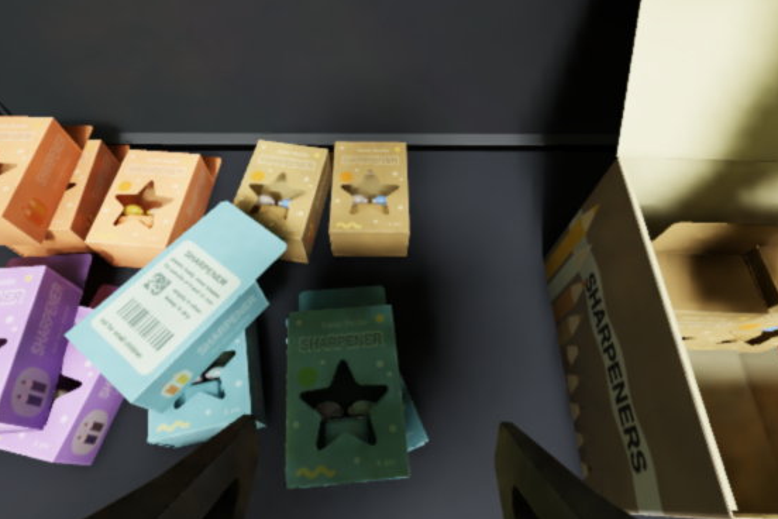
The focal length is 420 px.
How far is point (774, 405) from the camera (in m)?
0.24
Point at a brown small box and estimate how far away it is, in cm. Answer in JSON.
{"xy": [357, 169], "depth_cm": 28.5}
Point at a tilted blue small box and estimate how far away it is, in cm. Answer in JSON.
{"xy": [189, 292], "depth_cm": 20.7}
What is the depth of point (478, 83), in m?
0.30
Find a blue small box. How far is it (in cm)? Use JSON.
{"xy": [347, 422], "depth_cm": 18.2}
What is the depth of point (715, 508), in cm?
13.7
